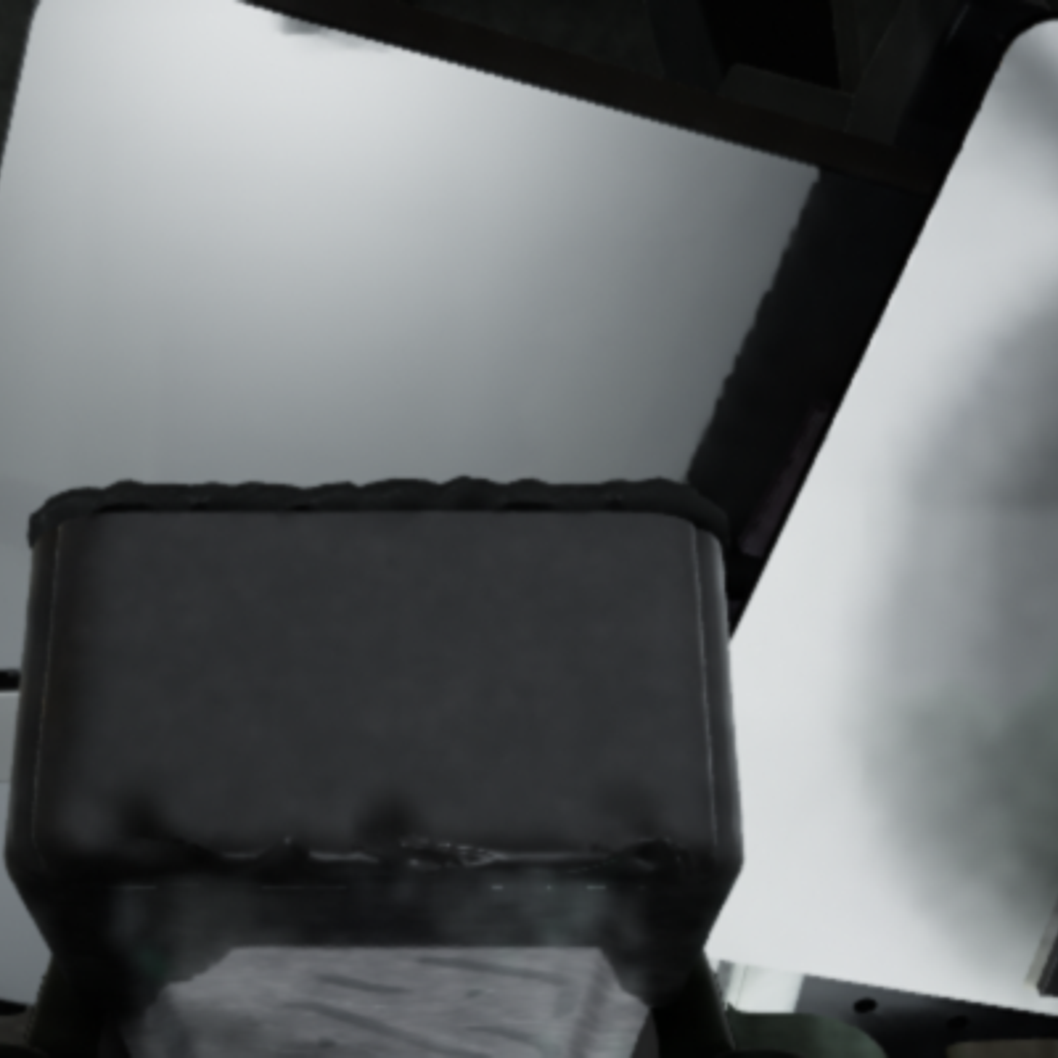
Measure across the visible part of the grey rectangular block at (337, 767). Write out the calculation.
Real size ≈ 4.9 cm
Endpoints: (10, 767), (737, 767)
Apparent size = 737 − 10 = 727 px
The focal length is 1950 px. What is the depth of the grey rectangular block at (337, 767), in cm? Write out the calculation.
Depth = focal length × real size / apparent size = 1950 × 4.9 / 727 = 13.1 cm
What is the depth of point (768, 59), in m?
0.839
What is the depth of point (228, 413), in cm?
38.1
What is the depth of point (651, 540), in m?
0.136
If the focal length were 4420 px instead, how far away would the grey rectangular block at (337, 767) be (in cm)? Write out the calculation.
Depth = focal length × real size / apparent size = 4420 × 4.9 / 727 = 29.8 cm
